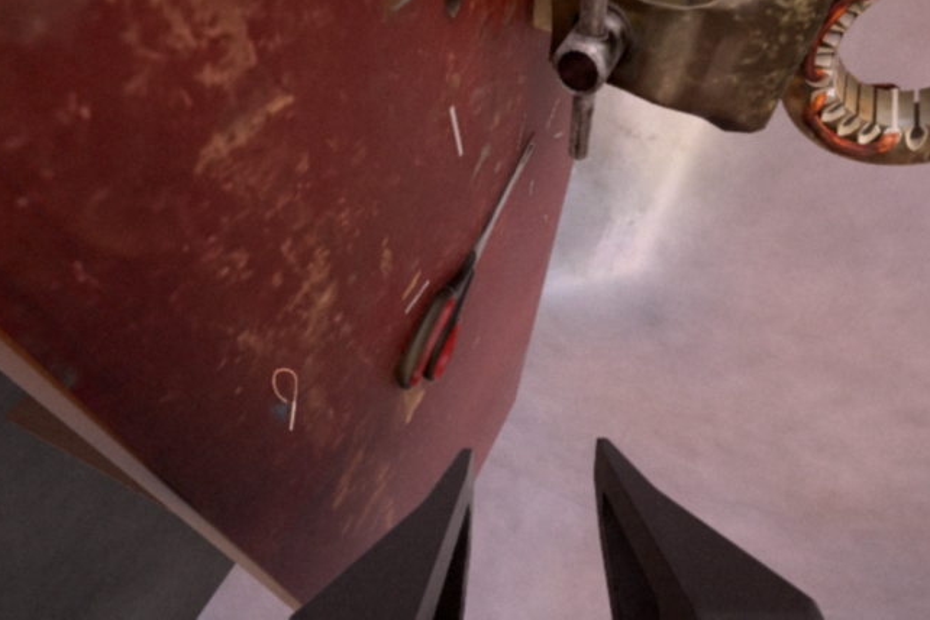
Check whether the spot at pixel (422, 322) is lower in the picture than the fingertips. no
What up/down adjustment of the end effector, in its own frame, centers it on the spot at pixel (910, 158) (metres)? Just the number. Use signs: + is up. 0.033
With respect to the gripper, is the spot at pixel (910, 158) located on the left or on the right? right
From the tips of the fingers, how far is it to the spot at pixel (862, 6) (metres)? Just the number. 0.301
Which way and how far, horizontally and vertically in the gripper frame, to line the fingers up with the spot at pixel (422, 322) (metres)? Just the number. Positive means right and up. -0.068, -0.070
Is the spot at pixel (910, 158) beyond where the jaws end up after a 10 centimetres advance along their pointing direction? yes
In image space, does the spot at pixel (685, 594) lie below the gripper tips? yes
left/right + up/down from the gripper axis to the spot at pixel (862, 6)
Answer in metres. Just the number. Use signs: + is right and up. 0.177, 0.116
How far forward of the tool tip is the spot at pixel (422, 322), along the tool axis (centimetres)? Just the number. 20.8
